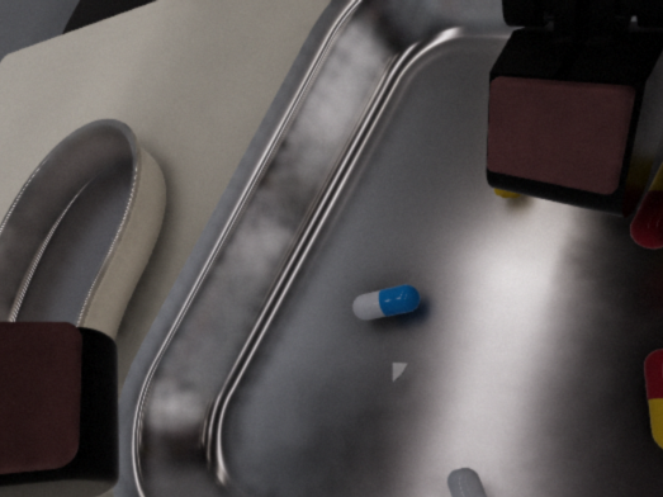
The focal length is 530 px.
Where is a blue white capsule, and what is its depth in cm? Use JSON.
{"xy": [398, 296], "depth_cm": 14.1}
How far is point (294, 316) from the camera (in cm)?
17.0
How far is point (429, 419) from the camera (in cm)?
13.3
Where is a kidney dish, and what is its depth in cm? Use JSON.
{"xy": [66, 254], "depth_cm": 27.3}
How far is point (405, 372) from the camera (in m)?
0.14
